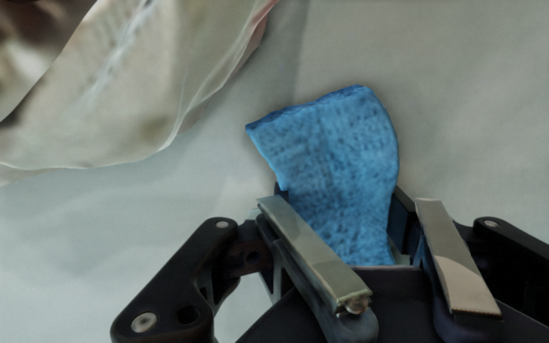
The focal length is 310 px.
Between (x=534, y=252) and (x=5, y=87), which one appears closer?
(x=534, y=252)

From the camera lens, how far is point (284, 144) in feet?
0.47

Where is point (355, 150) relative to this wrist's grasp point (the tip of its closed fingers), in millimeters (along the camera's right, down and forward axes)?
(6, -23, -26)

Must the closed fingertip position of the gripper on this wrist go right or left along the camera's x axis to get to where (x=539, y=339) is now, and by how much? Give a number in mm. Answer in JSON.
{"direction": "right", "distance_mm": 29}

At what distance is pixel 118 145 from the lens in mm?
108

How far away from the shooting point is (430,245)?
0.292 ft

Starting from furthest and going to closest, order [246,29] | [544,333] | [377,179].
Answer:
[377,179] → [246,29] → [544,333]

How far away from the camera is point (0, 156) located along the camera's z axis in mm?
105

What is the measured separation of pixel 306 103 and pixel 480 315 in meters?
0.11

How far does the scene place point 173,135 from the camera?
12.5cm

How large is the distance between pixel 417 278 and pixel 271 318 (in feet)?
0.15

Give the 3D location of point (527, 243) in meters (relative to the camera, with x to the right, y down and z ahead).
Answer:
(0.084, 0.024, 0.103)

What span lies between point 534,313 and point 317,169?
0.301 feet

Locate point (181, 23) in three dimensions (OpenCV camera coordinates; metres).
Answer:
(-0.029, -0.046, 0.097)

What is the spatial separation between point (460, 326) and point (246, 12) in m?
0.11

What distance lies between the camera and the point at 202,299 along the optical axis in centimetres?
8.0

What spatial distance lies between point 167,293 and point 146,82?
0.06 m

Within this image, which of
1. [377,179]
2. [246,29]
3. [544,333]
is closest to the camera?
[544,333]

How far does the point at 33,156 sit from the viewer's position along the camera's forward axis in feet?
0.36

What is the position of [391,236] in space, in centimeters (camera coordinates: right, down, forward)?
(5.5, 3.1, 14.8)

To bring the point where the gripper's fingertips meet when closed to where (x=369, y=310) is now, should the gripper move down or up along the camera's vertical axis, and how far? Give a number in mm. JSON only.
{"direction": "down", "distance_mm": 19}

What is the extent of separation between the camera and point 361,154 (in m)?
0.14

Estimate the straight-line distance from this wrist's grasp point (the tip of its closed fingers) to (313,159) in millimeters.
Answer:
33

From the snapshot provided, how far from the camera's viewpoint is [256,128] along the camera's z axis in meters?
0.14

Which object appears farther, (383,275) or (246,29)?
(246,29)

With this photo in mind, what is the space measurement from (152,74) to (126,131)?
0.02 meters

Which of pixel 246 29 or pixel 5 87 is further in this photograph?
pixel 5 87
